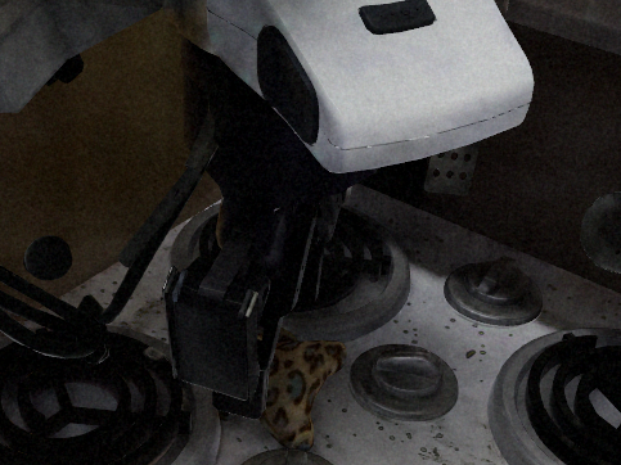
<question>Estimate the distance from the camera to the hanging slotted spatula at (446, 183).</question>
<answer>543 millimetres</answer>
<question>Looking at this photo, is pixel (440, 62) or pixel (419, 438) farther from where the picture was taken?</question>
<answer>pixel (419, 438)</answer>
<question>So how far away from us is the hob knob at (505, 272) in this picture?</question>
<answer>565 millimetres</answer>
<question>How far back is pixel (418, 307) relative to pixel (205, 149), as seen by the camera?</question>
<answer>264 millimetres</answer>
<question>Pixel (495, 256) or pixel (90, 437): which one is nearer the camera?</question>
<answer>pixel (90, 437)</answer>
<question>please estimate depth for pixel (165, 96)</question>
<answer>560 millimetres</answer>
